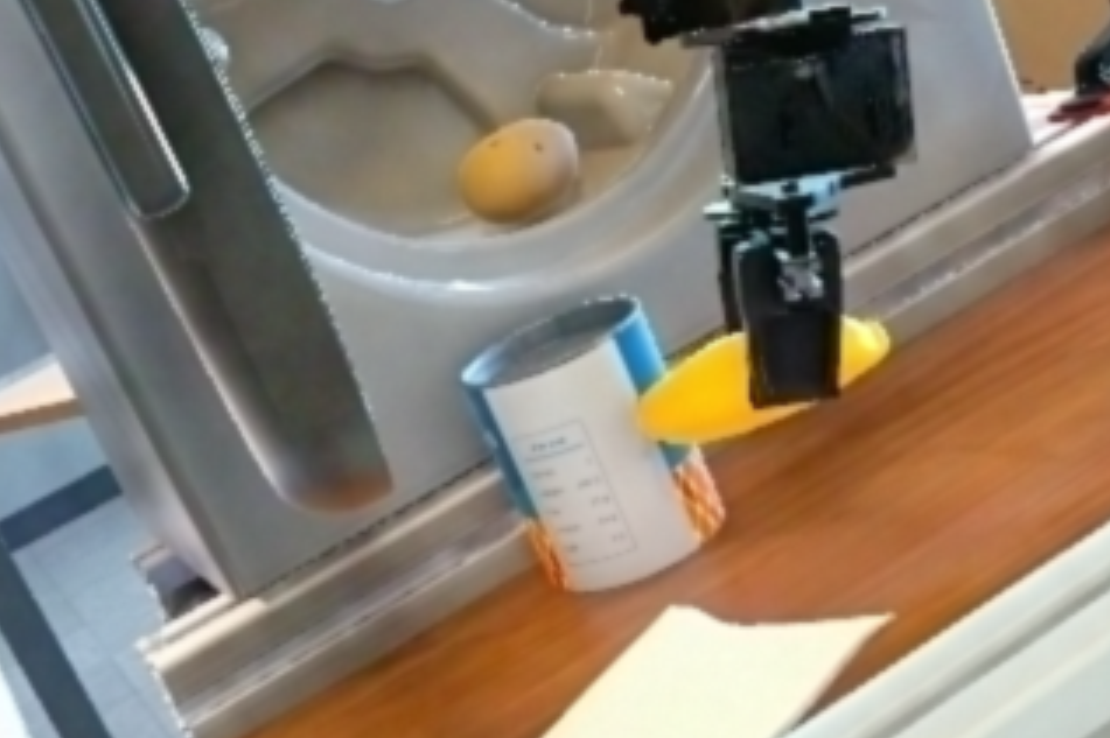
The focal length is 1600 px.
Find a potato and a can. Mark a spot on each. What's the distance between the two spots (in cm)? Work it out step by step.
Potato: at (512, 187), depth ≈ 61.5 cm
Can: at (607, 355), depth ≈ 51.3 cm
Gap in the image plane ≈ 7.4 cm
Depth gap = 61.5 − 51.3 = 10.2 cm
Distance = √(gap in the image plane² + depth gap²) = √(7.4² + 10.2²) = 12.6 cm
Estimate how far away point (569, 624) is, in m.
0.523
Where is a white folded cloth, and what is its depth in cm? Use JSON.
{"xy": [642, 718], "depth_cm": 43.2}
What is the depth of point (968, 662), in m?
0.325
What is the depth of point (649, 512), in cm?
52.4
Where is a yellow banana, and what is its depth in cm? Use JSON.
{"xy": [691, 389], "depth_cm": 48.1}
